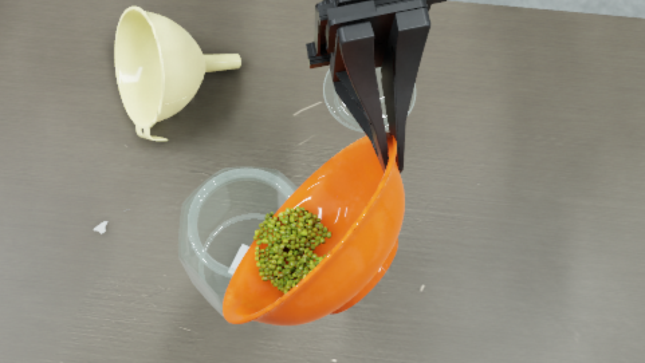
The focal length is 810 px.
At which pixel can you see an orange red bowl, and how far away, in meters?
[366,237], 0.508 meters

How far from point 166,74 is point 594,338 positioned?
472 millimetres

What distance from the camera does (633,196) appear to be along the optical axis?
821 millimetres

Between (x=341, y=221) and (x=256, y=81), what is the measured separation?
0.887 ft

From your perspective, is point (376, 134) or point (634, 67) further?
point (634, 67)

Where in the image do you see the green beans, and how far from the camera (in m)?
(263, 275), 0.616 m

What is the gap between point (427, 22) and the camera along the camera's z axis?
49.1 centimetres

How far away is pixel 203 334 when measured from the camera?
2.482 ft

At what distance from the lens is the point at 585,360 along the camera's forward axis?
2.497 feet

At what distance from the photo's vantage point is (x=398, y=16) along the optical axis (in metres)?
0.49

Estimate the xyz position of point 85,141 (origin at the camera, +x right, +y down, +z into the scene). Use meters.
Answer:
(-0.243, -0.041, 0.822)

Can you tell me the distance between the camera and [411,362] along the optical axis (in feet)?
2.48

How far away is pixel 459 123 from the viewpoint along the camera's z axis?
84.3cm

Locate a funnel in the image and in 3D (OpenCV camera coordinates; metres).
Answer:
(172,79), at (-0.141, -0.095, 0.754)

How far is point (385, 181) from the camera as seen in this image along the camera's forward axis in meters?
0.51

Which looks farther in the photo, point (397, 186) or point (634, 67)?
point (634, 67)

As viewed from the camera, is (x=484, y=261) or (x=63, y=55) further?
(x=63, y=55)

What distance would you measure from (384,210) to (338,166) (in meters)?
0.12

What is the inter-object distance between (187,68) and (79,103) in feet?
0.47

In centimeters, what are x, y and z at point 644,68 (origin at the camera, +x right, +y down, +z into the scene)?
(34.1, -11.9, 87.3)
